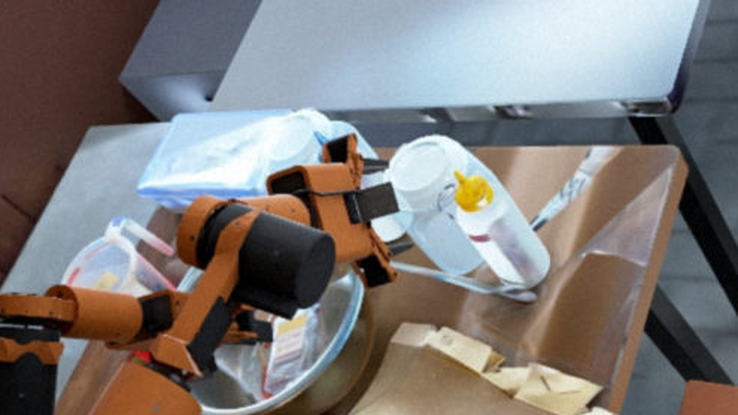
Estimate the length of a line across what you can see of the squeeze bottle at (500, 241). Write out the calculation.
Actual size ≈ 5.4 cm
Endpoints: (483, 255), (527, 221)
Apparent size = √((527 − 483)² + (255 − 221)²) = 56 px
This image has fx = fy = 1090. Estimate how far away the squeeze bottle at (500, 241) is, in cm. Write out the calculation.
Depth = focal length × actual size / apparent size = 1090 × 5.4 / 56 = 105.1 cm
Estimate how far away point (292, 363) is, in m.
1.173
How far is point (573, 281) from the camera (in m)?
1.079
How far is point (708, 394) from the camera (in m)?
1.123
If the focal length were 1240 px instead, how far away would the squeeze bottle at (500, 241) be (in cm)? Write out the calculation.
Depth = focal length × actual size / apparent size = 1240 × 5.4 / 56 = 119.6 cm
